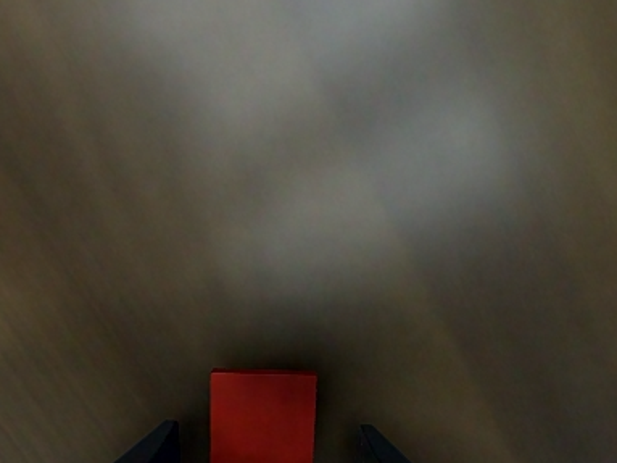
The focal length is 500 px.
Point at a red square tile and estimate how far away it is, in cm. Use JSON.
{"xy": [244, 417], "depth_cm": 12.3}
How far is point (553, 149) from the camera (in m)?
0.116
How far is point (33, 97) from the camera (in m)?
0.111
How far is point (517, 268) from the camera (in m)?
0.122
